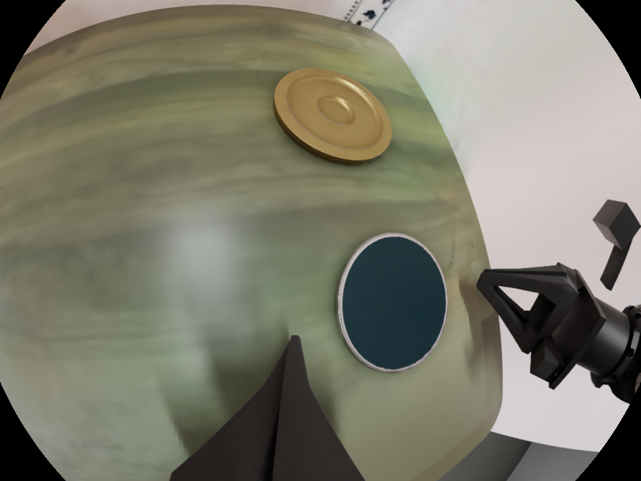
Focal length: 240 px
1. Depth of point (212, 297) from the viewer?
0.127 metres.
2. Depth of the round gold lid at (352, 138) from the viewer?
0.186 metres.
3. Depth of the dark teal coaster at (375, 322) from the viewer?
0.154 metres.
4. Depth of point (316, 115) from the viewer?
0.179 metres.
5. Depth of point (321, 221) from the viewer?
0.164 metres.
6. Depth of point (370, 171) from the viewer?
0.191 metres.
